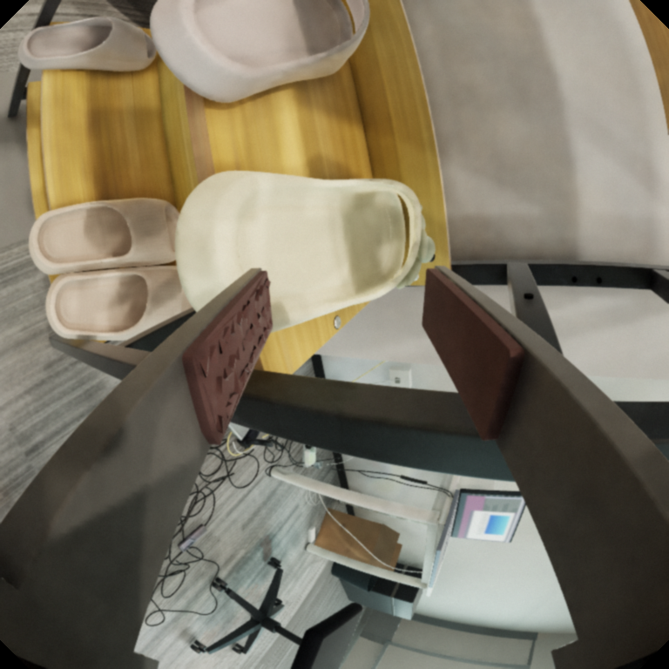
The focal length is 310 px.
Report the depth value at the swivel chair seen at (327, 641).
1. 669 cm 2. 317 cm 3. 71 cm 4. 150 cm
3
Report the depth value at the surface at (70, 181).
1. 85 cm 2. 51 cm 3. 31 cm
3
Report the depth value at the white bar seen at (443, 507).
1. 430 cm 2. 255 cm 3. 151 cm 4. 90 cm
4
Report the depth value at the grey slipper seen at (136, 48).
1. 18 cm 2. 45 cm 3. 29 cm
3
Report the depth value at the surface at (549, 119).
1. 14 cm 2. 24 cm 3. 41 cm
2
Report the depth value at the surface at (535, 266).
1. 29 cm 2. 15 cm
1
